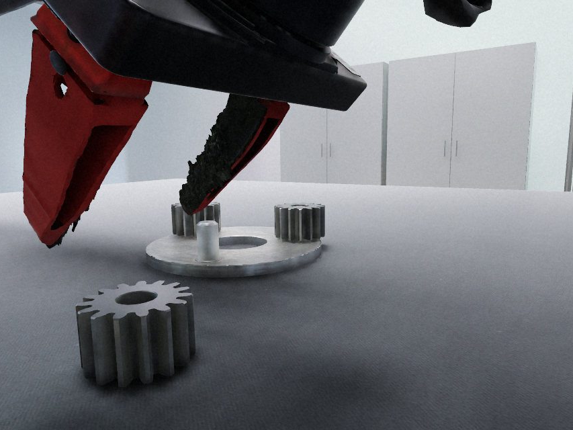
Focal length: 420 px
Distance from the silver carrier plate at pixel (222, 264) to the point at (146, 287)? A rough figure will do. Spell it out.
ten centimetres
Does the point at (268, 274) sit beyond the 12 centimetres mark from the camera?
yes
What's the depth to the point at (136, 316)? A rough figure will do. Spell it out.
fourteen centimetres
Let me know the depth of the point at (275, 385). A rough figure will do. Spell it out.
fourteen centimetres
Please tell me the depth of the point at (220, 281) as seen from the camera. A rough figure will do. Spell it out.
twenty-six centimetres
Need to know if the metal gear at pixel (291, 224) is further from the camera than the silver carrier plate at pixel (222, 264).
yes
